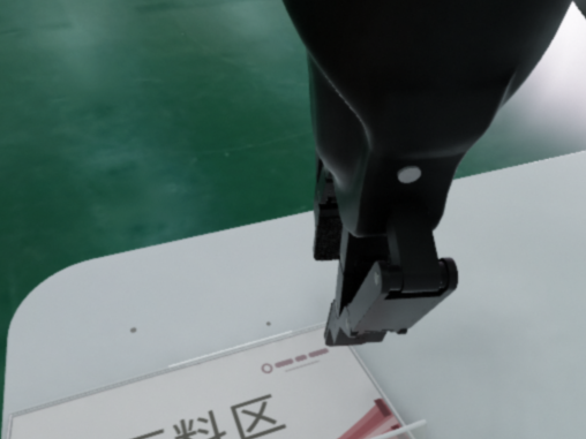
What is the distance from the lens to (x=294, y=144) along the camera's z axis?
6.068ft

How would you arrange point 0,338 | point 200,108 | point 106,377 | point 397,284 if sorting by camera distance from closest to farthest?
point 397,284
point 106,377
point 0,338
point 200,108

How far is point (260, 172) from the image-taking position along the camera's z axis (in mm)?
1714

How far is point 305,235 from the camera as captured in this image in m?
0.413

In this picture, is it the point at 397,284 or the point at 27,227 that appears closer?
the point at 397,284

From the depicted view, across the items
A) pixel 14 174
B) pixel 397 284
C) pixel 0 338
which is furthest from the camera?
pixel 14 174

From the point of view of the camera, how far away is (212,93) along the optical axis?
213.3 centimetres

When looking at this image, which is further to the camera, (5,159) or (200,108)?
(200,108)

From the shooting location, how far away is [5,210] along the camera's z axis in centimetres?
152.9

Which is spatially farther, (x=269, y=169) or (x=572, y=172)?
(x=269, y=169)

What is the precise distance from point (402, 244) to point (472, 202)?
33.5 centimetres

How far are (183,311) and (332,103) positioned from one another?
0.249 meters

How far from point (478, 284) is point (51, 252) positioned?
1299 millimetres

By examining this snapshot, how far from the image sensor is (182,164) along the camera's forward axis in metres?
1.738

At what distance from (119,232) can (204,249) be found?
45.53 inches

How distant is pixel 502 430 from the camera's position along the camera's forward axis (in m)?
0.293

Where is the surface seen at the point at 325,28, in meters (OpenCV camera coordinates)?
(0.007, -0.041, 0.111)

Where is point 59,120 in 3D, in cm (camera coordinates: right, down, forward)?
(-89.8, -38.1, 194.0)

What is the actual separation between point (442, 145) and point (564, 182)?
41.1 centimetres

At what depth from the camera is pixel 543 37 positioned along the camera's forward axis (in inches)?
4.50

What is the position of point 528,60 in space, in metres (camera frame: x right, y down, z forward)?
(0.053, -0.036, 0.117)

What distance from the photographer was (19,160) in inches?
68.09

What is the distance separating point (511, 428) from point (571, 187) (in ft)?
0.869
